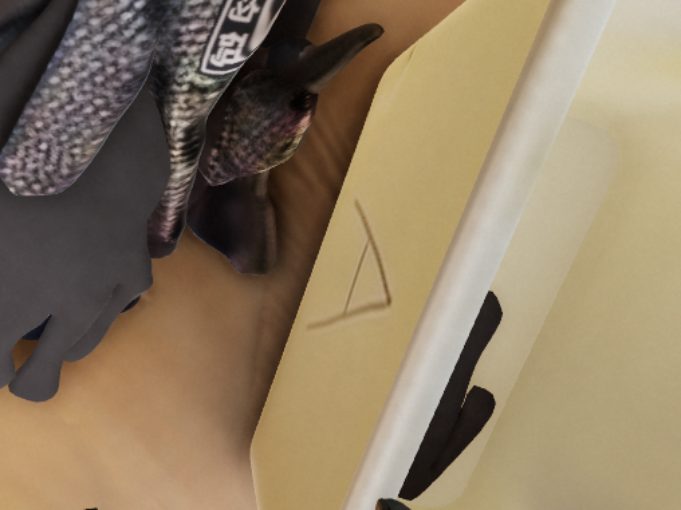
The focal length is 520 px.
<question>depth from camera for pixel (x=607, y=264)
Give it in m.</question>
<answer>Roughly 0.310 metres</answer>
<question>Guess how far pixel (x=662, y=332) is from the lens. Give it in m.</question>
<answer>Roughly 0.276 metres</answer>
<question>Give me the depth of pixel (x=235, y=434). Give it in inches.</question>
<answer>Roughly 10.7 inches</answer>
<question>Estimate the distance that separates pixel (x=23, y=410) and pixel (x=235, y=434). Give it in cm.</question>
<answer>Roughly 11.3 centimetres</answer>
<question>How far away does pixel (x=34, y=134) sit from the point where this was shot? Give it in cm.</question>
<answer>Roughly 15.3 centimetres</answer>
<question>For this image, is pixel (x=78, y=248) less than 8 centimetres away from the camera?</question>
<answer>Nope</answer>
